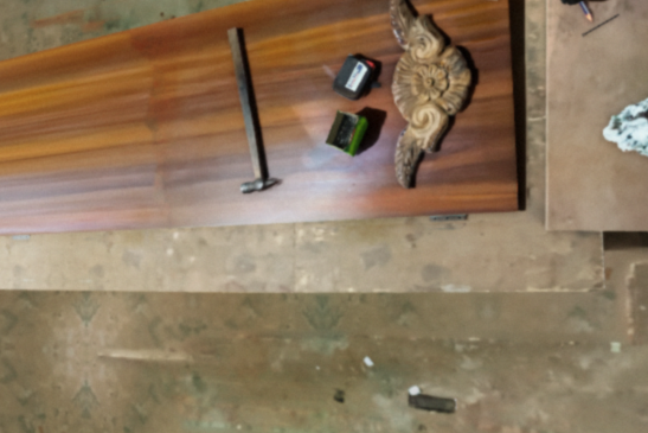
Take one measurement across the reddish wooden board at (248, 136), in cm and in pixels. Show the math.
True size: about 53.5 cm
Edge pixels: (242, 2), (252, 224)
Size in pixels = sqrt((252 - 242)^2 + (224 - 2)^2) = 222 px
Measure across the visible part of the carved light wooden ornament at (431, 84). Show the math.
True size: about 15.5 cm
Edge pixels: (392, 86), (471, 84)
Size in pixels = sqrt((471 - 392)^2 + (86 - 84)^2) = 79 px
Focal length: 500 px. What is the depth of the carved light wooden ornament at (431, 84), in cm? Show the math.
Depth = focal length * true size / size in pixels = 500 * 15.5 / 79 = 98.1 cm
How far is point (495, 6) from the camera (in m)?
0.990
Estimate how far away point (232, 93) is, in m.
1.223
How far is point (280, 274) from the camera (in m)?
1.196
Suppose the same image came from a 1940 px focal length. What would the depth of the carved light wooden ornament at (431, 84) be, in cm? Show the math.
Depth = focal length * true size / size in pixels = 1940 * 15.5 / 79 = 380.6 cm
